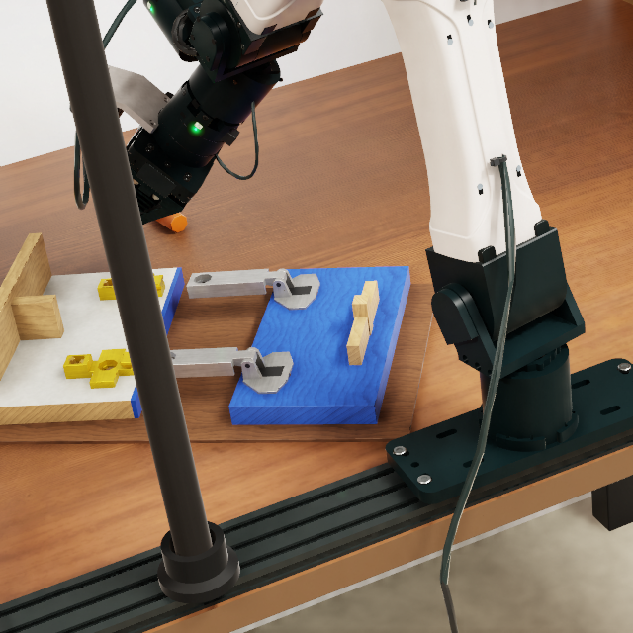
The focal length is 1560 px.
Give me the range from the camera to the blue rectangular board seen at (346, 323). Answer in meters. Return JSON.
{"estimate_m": 1.27}
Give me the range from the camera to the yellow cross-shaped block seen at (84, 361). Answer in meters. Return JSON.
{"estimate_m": 1.25}
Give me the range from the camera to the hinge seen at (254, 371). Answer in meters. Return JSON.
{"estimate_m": 1.21}
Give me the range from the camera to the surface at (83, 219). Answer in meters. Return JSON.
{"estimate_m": 1.55}
